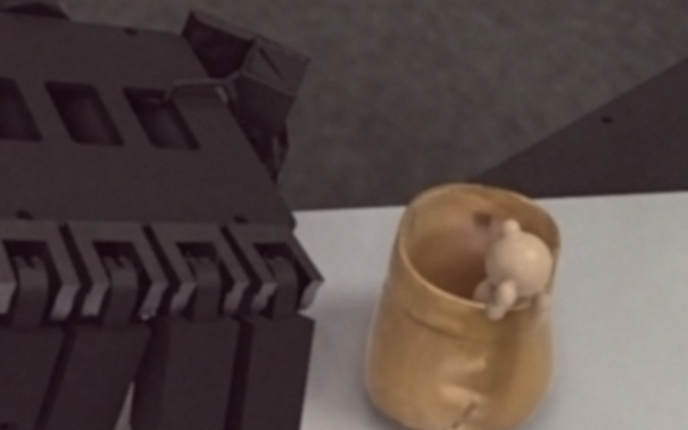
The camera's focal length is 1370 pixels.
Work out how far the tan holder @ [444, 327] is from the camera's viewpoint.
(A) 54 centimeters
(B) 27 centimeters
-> (A) 54 centimeters
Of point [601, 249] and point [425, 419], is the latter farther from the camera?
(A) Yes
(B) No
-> (B) No
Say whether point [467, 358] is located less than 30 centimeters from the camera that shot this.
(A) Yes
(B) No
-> (B) No
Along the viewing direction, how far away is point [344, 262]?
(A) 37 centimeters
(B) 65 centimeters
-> (B) 65 centimeters
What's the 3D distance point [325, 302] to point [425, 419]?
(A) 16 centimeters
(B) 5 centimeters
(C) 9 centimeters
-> (C) 9 centimeters
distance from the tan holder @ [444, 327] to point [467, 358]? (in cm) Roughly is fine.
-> 2 centimeters
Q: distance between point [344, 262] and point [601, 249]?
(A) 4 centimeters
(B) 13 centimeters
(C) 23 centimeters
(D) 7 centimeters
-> (B) 13 centimeters
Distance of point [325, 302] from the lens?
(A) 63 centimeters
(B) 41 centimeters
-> (A) 63 centimeters
